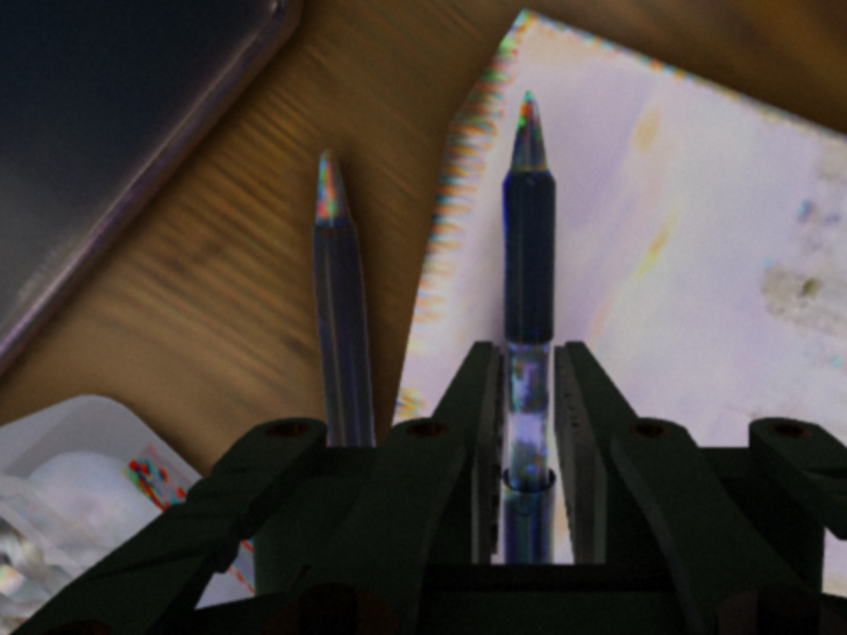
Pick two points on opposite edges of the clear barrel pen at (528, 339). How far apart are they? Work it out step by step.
Actual size: about 10.0 cm
Endpoints: (528, 91), (528, 492)
Size in the image = 492 - 91 = 401 px
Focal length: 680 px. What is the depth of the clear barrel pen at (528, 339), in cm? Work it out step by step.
Depth = focal length * actual size / size in the image = 680 * 10.0 / 401 = 17.0 cm
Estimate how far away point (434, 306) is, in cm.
17.8
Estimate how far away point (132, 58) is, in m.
0.153
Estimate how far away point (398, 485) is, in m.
0.079
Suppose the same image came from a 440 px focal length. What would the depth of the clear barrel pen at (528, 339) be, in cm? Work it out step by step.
Depth = focal length * actual size / size in the image = 440 * 10.0 / 401 = 11.0 cm
